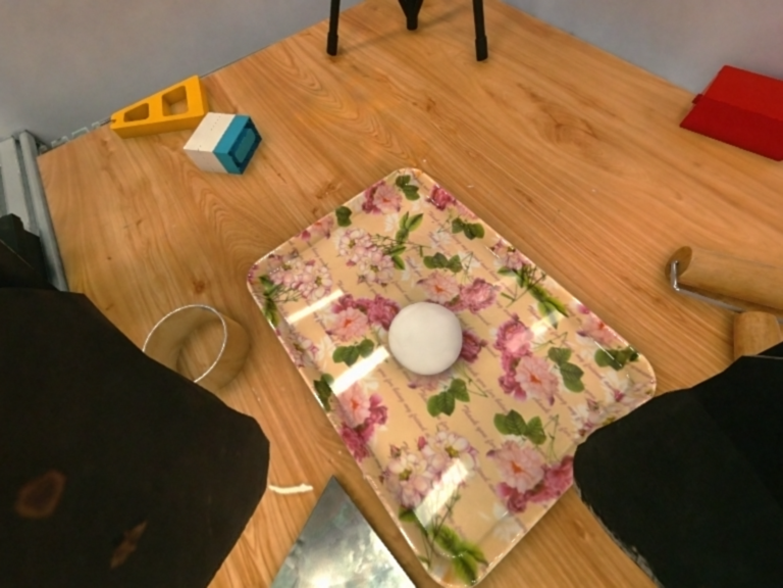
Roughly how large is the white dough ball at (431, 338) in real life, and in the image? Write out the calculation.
Actual span ≈ 5.7 cm
Endpoints: (388, 338), (461, 338)
Span in the image = 461 - 388 = 73 px
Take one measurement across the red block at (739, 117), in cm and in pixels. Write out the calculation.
Actual span ≈ 7.6 cm
Endpoints: (730, 144), (755, 73)
Span in the image = √((755 - 730)² + (144 - 73)²) = 75 px
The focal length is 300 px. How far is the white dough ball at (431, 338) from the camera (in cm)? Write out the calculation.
Depth = focal length × actual span / span in the image = 300 × 5.7 / 73 = 23.4 cm
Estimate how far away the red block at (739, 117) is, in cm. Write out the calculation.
Depth = focal length × actual span / span in the image = 300 × 7.6 / 75 = 30.4 cm
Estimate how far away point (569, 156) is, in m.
0.332
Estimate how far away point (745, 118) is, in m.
0.299
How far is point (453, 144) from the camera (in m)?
0.355
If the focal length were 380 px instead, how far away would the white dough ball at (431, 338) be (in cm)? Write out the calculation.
Depth = focal length × actual span / span in the image = 380 × 5.7 / 73 = 29.7 cm
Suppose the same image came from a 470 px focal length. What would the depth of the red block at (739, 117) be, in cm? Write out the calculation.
Depth = focal length × actual span / span in the image = 470 × 7.6 / 75 = 47.6 cm
